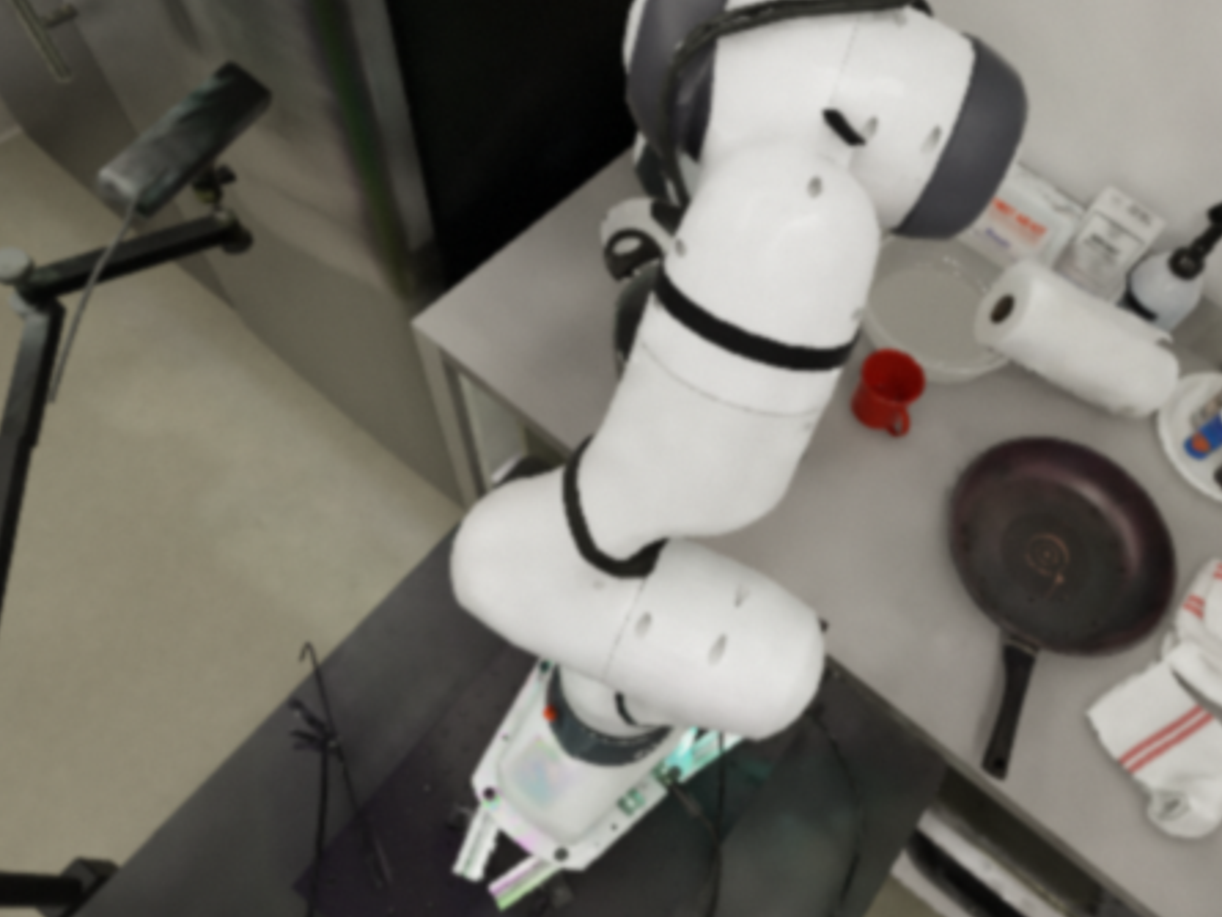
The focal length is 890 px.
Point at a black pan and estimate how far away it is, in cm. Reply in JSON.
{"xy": [1036, 525], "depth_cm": 123.9}
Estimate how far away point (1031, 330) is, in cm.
116.6
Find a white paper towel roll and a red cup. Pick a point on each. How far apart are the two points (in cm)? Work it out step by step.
White paper towel roll: at (1080, 355), depth ≈ 119.9 cm
Red cup: at (885, 388), depth ≈ 130.1 cm
Difference in the image plane ≈ 24.5 cm
Depth difference = 130.1 - 119.9 = 10.2 cm
Distance = √(difference in the image plane² + depth difference²) = √(24.5² + 10.2²) = 26.5 cm
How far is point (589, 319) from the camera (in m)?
1.28
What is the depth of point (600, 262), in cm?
132.7
